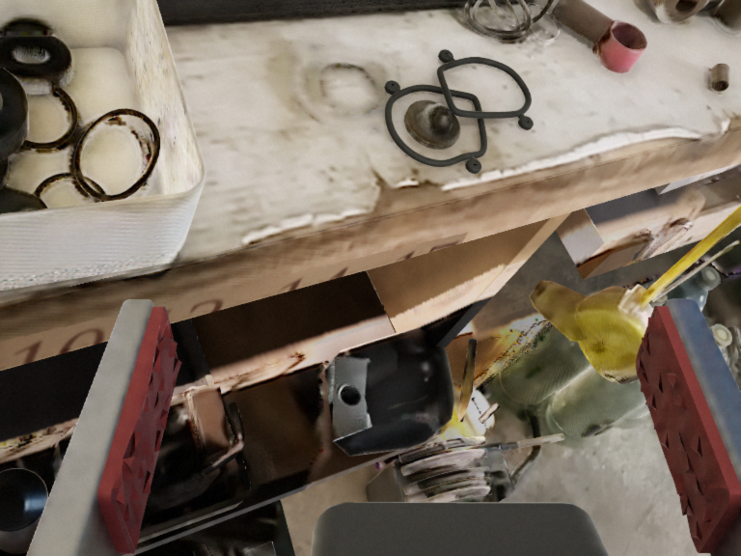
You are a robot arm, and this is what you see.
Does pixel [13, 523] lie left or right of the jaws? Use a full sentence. With the gripper as reference, pixel [13, 523] sits to the left.
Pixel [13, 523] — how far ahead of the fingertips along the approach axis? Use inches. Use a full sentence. Along the tool axis, pixel [13, 523] sits beyond the tool tip by 6.3 in.
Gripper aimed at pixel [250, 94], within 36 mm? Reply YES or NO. NO
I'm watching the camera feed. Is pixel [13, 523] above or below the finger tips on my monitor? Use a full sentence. In the photo, pixel [13, 523] is below the finger tips.
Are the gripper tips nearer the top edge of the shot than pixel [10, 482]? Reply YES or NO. YES.
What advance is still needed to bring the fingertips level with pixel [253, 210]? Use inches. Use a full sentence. In the pointing direction, the distance still to close between the jaws and pixel [253, 210] is 3.9 in.
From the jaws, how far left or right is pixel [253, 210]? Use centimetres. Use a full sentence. The left/right displacement of pixel [253, 210] relative to the tool tip is 4.4 cm left.
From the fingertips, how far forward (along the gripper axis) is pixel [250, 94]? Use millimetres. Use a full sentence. The approach depth from the fingertips to pixel [250, 94] is about 145 mm.
